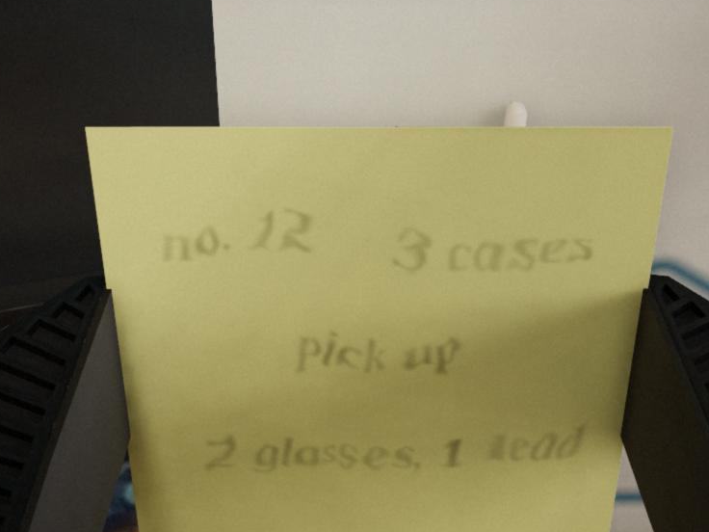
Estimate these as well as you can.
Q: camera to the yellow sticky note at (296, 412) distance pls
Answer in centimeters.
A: 16.8
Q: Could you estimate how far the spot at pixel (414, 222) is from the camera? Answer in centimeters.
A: 15.1
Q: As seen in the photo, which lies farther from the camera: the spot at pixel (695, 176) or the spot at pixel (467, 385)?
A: spot at pixel (695, 176)
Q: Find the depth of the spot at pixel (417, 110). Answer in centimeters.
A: 18.4
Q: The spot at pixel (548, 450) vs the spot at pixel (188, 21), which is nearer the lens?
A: spot at pixel (548, 450)
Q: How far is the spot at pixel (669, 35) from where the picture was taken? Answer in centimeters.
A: 17.9
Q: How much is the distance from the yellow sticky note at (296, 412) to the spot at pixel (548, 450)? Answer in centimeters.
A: 3.9
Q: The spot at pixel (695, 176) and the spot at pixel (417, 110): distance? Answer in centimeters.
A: 5.0
